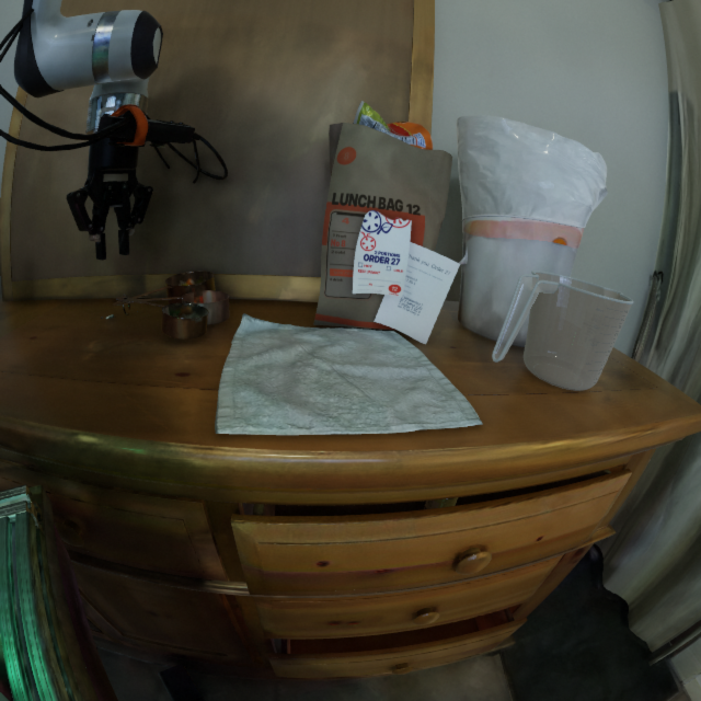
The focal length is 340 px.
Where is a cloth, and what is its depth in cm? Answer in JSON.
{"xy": [365, 371], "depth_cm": 34.6}
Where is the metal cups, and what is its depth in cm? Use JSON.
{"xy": [210, 305], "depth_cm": 42.9}
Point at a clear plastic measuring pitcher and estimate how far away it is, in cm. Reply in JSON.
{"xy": [566, 333], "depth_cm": 31.9}
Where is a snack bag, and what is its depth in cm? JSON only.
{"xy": [393, 129], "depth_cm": 43.7}
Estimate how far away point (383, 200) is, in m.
0.438
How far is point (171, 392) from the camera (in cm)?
27.8
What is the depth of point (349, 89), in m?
0.469
